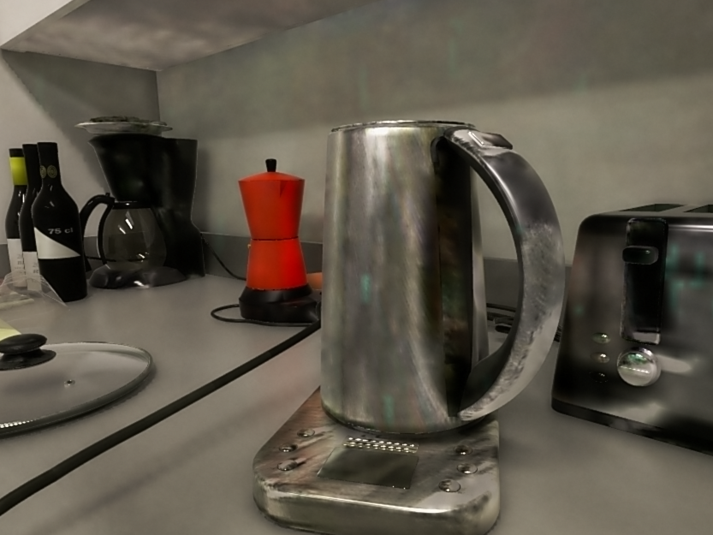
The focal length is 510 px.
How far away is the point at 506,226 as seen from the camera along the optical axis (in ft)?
2.35

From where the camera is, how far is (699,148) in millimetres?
551

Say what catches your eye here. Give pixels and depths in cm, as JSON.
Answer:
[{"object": "metal kettle", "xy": [395, 290], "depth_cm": 36.0}, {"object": "black coffee maker", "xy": [147, 177], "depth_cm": 111.6}, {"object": "clear plastic bag", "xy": [0, 311], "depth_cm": 79.4}]

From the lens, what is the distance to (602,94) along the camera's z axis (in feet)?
2.00

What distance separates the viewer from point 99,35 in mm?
979

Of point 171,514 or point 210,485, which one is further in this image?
point 210,485

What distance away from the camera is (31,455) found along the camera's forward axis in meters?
0.42

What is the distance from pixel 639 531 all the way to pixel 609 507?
0.081 feet

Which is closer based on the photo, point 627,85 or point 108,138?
point 627,85

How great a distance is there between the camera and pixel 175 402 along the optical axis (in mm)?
387

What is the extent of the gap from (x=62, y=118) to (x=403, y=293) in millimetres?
1104

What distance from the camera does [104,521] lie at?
0.33 meters

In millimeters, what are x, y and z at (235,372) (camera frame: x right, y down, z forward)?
(-101, 88, 431)

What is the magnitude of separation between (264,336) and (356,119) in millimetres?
406

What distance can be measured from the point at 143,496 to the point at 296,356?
0.950 ft

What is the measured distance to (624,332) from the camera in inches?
16.01

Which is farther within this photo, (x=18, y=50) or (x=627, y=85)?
(x=18, y=50)

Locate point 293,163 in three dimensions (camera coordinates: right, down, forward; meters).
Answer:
(-0.123, -0.202, 1.002)
